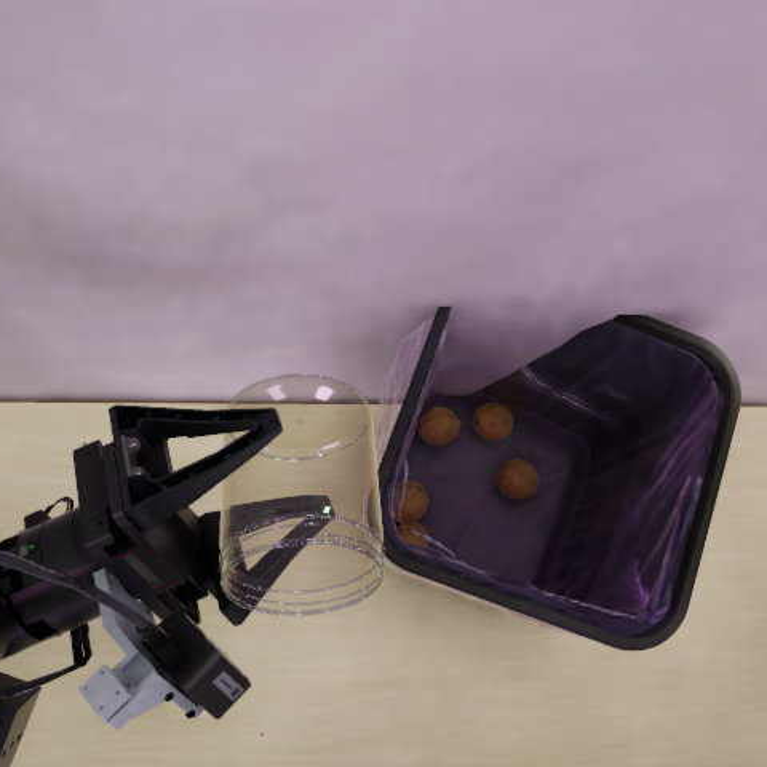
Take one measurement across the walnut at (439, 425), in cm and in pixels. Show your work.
Physical span ~ 3.5 cm
Endpoints: (425, 440), (452, 412)
Apparent span = sqrt((452 - 425)**2 + (440 - 412)**2) = 39 px
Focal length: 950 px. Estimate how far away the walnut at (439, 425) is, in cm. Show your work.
Depth = focal length * physical span / apparent span = 950 * 3.5 / 39 = 85.3 cm
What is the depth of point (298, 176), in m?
0.435
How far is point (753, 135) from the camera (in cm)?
41.1
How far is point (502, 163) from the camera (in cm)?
43.5
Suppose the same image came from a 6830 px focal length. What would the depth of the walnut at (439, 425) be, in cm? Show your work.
Depth = focal length * physical span / apparent span = 6830 * 3.5 / 39 = 612.9 cm
